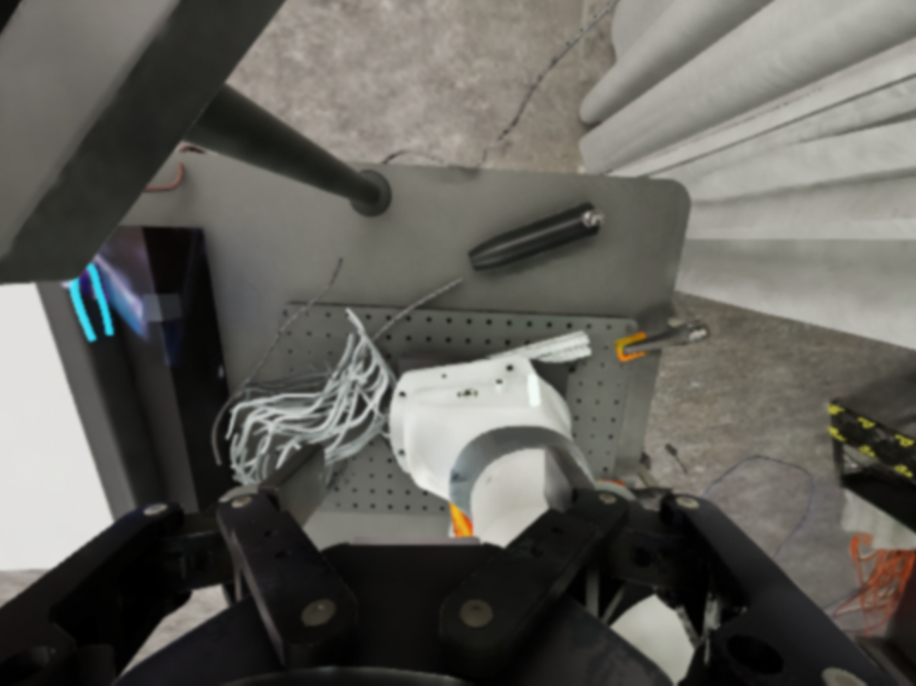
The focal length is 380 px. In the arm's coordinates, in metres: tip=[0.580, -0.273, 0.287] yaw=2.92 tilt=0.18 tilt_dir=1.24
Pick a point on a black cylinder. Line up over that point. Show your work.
Black cylinder: at (519, 246)
Going straight down, the gripper lands at: (459, 306)
Gap right in the image: about 0.069 m
Gap up in the image: about 0.076 m
Image right, in the arm's axes = (cos(yaw), sin(yaw)) = (cos(2.92), sin(2.92)) = (-0.976, 0.220)
Image up, in the arm's axes = (-sin(yaw), cos(yaw)) = (-0.220, -0.976)
Move = gap right * image right + gap up * image up = 0.069 * (-0.976, 0.220) + 0.076 * (-0.220, -0.976) = (-0.084, -0.059) m
Goal = tip + move = (0.580, -0.273) + (-0.084, -0.059) = (0.496, -0.332) m
Length of the move = sqrt((-0.084)^2 + (-0.059)^2) = 0.103 m
Lined up already (within 0.02 m)? 0.103 >= 0.02, so no
